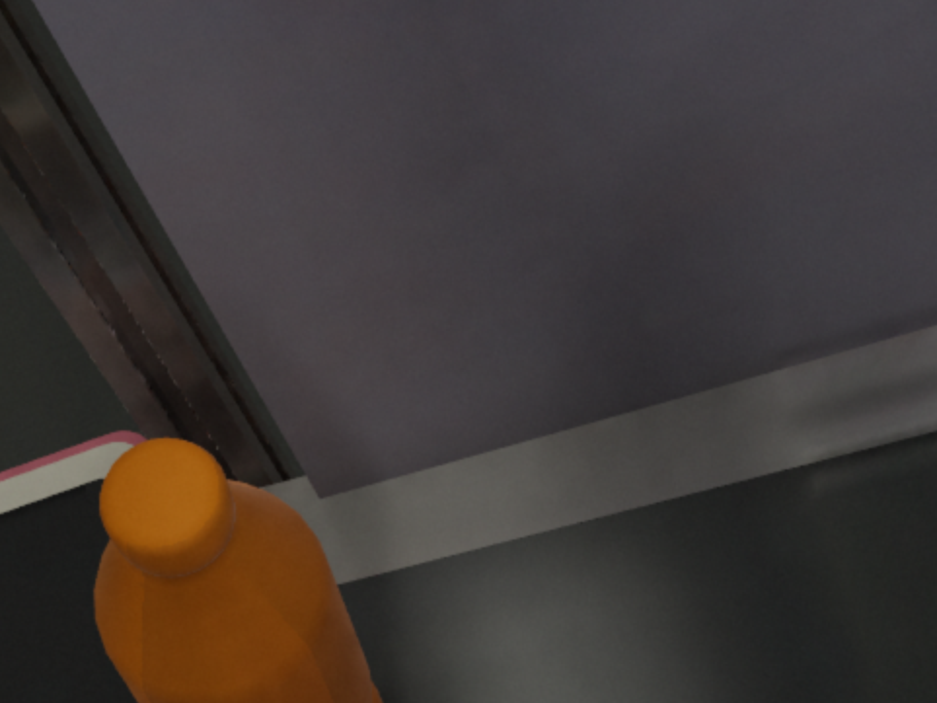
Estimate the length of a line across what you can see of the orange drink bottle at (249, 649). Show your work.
Physical span ≈ 6.2 cm
Opposite edges: (133, 695), (346, 612)
Span in the image = √((346 - 133)² + (695 - 612)²) = 229 px
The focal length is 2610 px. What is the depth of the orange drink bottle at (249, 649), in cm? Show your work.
Depth = focal length · physical span / span in the image = 2610 · 6.2 / 229 = 70.7 cm
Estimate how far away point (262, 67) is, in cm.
67.2
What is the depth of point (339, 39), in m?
0.668
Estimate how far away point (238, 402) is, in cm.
87.7
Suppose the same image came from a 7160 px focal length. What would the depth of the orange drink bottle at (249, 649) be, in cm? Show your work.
Depth = focal length · physical span / span in the image = 7160 · 6.2 / 229 = 193.9 cm
